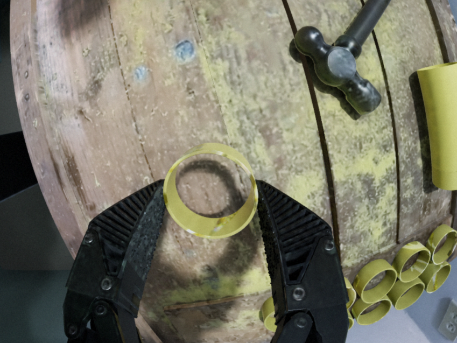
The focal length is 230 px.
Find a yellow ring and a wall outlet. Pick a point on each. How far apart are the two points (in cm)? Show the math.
Yellow ring: at (244, 212), depth ≈ 13.4 cm
Wall outlet: at (451, 305), depth ≈ 27.7 cm
Gap in the image plane ≈ 56.7 cm
Depth gap = 27.7 - 13.4 = 14.3 cm
Total distance = √(gap in the image plane² + depth gap²) = √(56.7² + 14.3²) = 58.5 cm
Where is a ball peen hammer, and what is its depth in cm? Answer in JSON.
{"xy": [340, 67], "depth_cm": 16.0}
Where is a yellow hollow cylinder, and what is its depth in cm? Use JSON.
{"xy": [440, 179], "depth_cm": 17.8}
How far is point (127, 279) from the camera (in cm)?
8.0
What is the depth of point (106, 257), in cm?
8.1
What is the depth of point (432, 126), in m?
0.17
